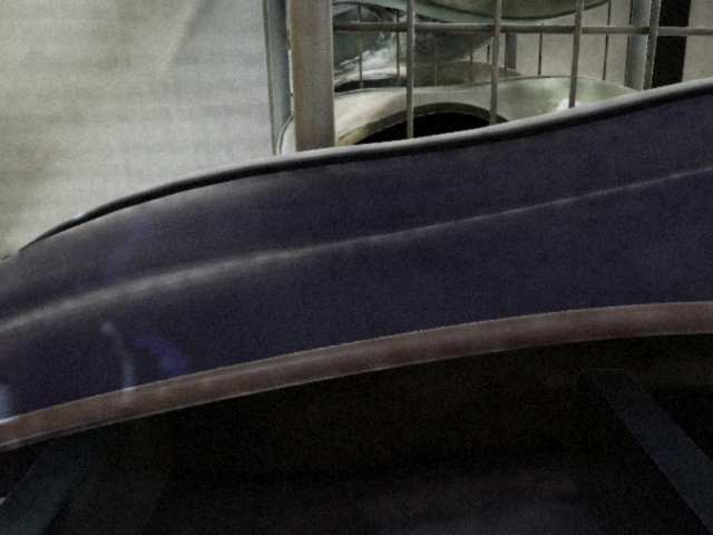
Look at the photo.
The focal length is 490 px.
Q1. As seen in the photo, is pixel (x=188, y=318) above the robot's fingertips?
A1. yes

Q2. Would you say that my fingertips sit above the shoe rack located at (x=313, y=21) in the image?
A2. no

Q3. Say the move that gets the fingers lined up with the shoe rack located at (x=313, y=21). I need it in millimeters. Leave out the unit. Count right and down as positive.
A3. (-14, -74)

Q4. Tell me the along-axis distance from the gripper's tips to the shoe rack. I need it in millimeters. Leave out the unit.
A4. 70

